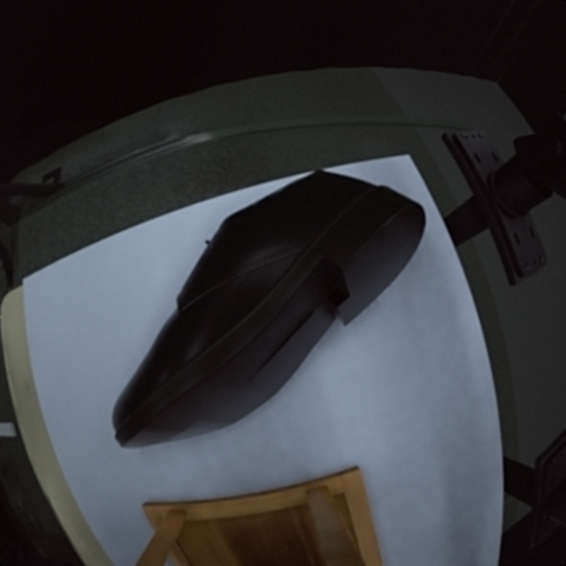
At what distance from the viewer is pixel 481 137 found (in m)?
0.27

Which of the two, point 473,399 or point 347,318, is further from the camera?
point 473,399

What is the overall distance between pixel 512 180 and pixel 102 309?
455 mm

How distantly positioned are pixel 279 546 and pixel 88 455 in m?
0.22

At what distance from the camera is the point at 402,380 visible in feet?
0.76

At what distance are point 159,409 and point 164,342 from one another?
4.0 cm

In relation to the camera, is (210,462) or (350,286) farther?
(210,462)

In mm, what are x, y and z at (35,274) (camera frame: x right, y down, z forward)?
(-306, -10, 244)

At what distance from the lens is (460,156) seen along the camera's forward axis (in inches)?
10.58

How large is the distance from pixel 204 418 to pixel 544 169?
0.35 meters

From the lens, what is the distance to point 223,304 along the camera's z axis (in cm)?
15.6

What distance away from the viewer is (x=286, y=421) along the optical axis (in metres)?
0.22

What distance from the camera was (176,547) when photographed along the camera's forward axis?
178mm

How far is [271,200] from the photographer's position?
0.18 m

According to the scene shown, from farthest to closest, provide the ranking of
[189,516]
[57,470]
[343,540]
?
[57,470], [189,516], [343,540]

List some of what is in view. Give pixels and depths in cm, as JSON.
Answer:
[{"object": "black leather shoe", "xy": [254, 317], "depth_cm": 15.0}]

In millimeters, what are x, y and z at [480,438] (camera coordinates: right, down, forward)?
(220, 173, 216)

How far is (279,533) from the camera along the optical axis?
19.0cm
